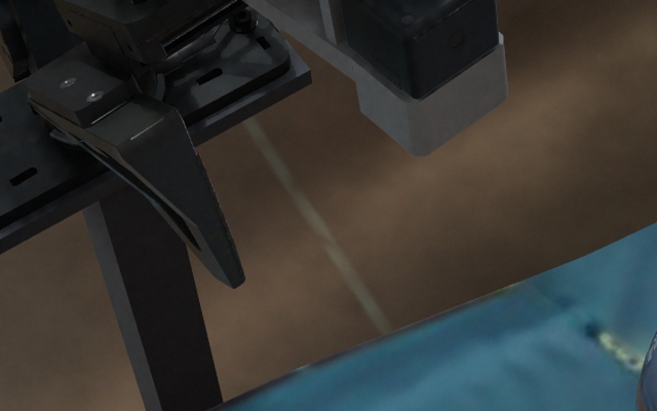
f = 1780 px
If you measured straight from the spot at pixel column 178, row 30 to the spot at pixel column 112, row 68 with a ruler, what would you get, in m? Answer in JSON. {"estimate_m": 0.033}
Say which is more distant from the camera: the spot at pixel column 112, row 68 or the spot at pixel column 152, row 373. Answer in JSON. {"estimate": "spot at pixel column 152, row 373"}
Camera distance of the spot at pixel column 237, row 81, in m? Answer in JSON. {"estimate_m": 0.927}
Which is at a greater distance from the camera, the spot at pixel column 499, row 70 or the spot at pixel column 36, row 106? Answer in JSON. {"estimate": "spot at pixel column 36, row 106"}
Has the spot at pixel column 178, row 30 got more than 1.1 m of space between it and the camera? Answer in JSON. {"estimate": false}
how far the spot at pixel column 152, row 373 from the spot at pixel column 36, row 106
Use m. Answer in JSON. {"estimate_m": 0.593}
